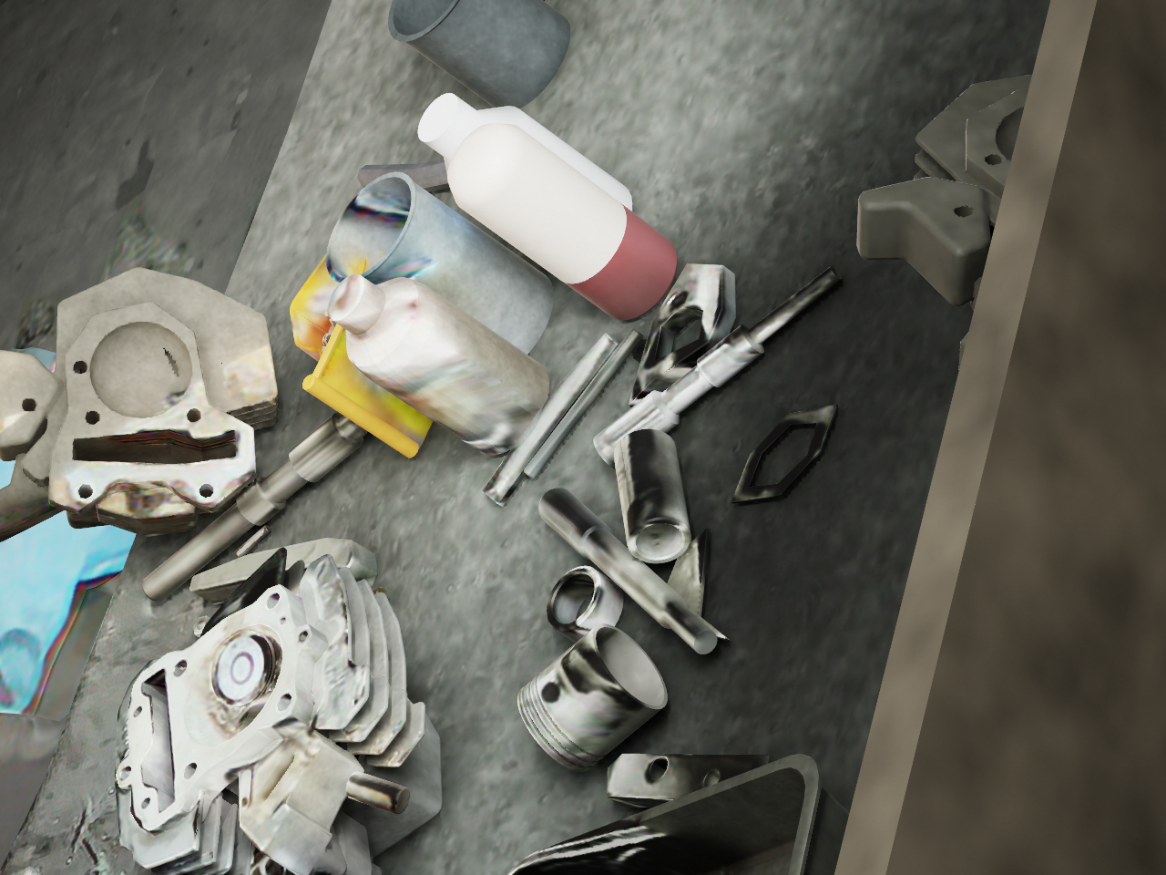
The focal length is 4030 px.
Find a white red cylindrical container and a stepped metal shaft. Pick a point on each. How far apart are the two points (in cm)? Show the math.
White red cylindrical container: pixel (499, 175), depth ≈ 191.5 cm
Stepped metal shaft: pixel (741, 349), depth ≈ 189.8 cm
Offset in the image plane ≈ 14.1 cm
Depth offset = 191.5 − 189.8 = 1.7 cm
Total distance = √(offset in the image plane² + depth offset²) = √(14.1² + 1.7²) = 14.2 cm
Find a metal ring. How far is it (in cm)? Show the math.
Location: (604, 597)
Opposite edges: (564, 636), (604, 576)
Size in the image = √((604 − 564)² + (636 − 576)²) = 72 px
True size ≈ 3.4 cm
Depth = focal length × true size ÷ size in the image = 4030 × 3.4 ÷ 72 = 190.3 cm
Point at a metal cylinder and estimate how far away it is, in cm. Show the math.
Location: (647, 485)
Opposite edges: (620, 501), (683, 491)
Size in the image = √((683 − 620)² + (501 − 491)²) = 64 px
True size ≈ 3.0 cm
Depth = focal length × true size ÷ size in the image = 4030 × 3.0 ÷ 64 = 188.9 cm
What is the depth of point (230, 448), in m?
2.158
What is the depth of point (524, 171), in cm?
191.8
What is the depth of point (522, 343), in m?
2.036
